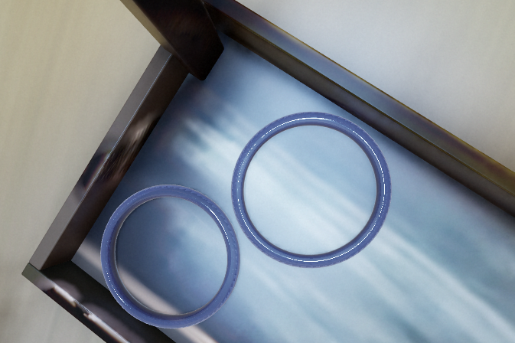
- width of the dark slate-blue bangle at pixel (383, 200), in centimetres? Leave out the unit.
= 6.8
